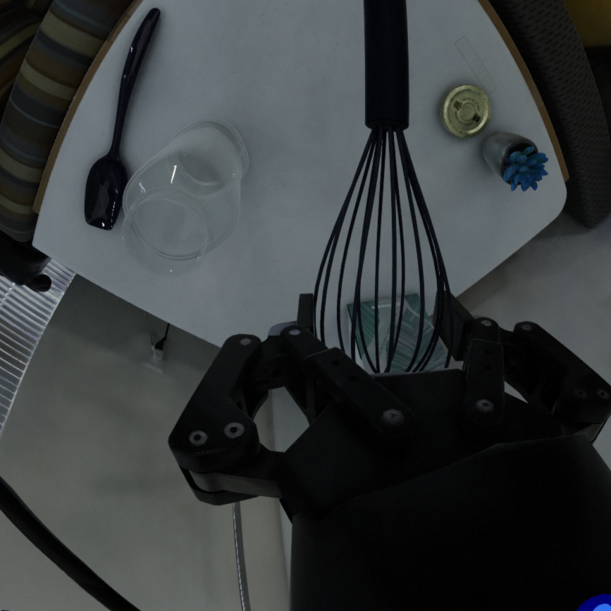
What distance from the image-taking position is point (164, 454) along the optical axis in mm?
697

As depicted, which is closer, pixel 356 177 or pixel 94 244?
pixel 356 177

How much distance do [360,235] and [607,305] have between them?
20.79 inches

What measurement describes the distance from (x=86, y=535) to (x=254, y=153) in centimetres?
76.9

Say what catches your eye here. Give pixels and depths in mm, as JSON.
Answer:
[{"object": "long thin metal pole", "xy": [237, 543], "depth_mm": 414}, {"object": "black whisk", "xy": [385, 3], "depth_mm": 101}, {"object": "clear jar", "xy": [175, 215], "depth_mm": 266}, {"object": "blue succulent", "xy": [506, 159], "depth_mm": 275}, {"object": "gold jar lid", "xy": [473, 107], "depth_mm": 268}, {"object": "black utensil", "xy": [109, 194], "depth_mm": 309}]

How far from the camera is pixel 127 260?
386mm

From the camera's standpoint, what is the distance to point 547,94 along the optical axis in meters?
0.307

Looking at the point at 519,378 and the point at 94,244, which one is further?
the point at 94,244

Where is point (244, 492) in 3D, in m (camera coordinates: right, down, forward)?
(-0.017, 0.051, 0.075)

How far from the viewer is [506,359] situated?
114 millimetres

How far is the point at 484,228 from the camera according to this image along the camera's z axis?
1.322ft

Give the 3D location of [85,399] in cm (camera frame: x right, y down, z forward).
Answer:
(-53.2, 23.3, 62.0)

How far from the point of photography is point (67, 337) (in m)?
0.662

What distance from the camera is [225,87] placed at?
0.253 metres

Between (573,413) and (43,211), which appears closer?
(573,413)

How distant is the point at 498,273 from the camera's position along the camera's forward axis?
65.8cm

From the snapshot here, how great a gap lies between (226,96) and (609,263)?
742 mm

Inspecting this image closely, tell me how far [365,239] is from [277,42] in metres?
0.245
